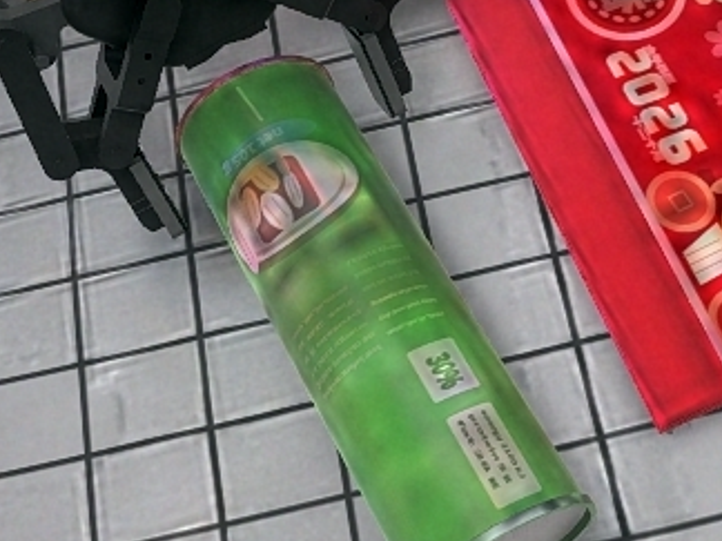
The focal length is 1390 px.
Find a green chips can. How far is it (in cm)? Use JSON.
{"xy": [379, 292], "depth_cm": 46.4}
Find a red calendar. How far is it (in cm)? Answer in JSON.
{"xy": [642, 119], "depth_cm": 54.6}
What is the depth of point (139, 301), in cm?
54.4
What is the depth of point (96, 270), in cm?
55.2
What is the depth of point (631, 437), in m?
0.500
